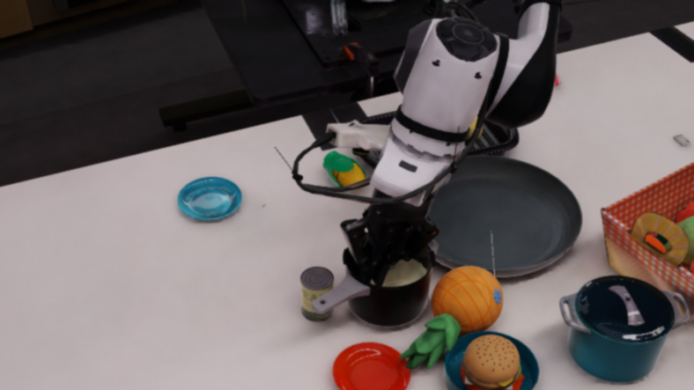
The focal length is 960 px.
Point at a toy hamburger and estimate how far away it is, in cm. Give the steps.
Location: (482, 368)
Opposite edges: (461, 366), (520, 366)
Apparent size = 520 - 461 = 59 px
Actual size ~ 6.9 cm
Distance from the camera = focal length * actual size / apparent size = 960 * 6.9 / 59 = 112.3 cm
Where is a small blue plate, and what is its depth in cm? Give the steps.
Location: (210, 194)
Opposite edges: (177, 198), (242, 198)
Apparent size = 242 - 177 = 65 px
Actual size ~ 10.0 cm
Distance from the camera = focal length * actual size / apparent size = 960 * 10.0 / 65 = 147.7 cm
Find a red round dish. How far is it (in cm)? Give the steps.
Location: (372, 372)
Opposite edges: (332, 372), (410, 372)
Apparent size = 410 - 332 = 78 px
Actual size ~ 9.7 cm
Distance from the camera = focal length * actual size / apparent size = 960 * 9.7 / 78 = 119.4 cm
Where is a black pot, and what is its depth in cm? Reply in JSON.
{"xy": [408, 309], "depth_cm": 122.5}
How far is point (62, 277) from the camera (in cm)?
137.1
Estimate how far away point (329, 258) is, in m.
1.363
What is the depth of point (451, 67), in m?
1.015
